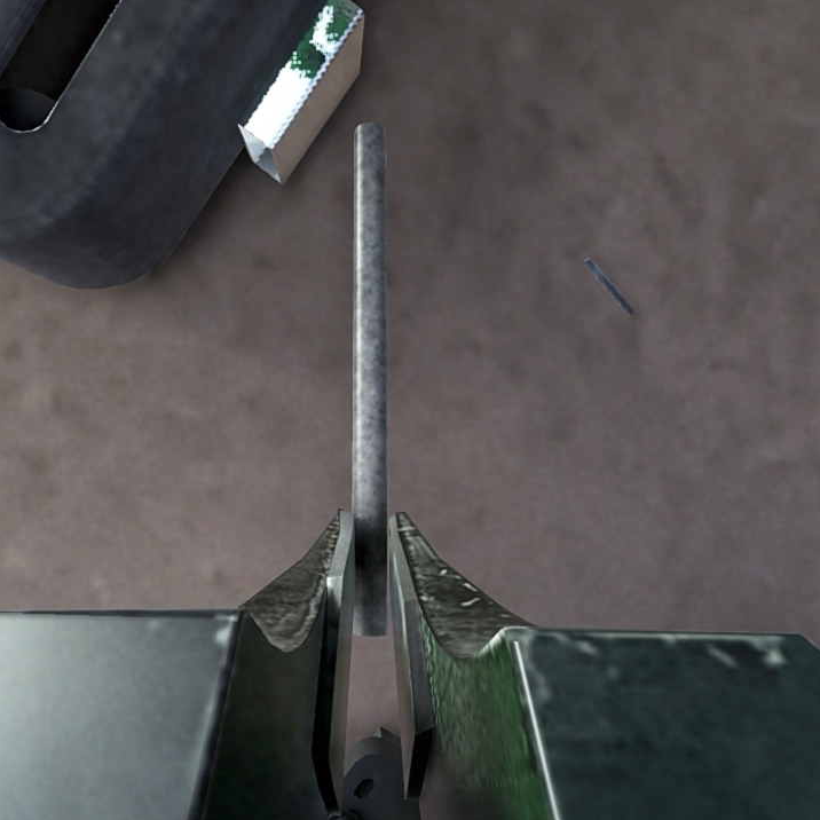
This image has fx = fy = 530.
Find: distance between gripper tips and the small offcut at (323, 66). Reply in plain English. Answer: The gap from the gripper tips to the small offcut at (323, 66) is around 0.138 metres.
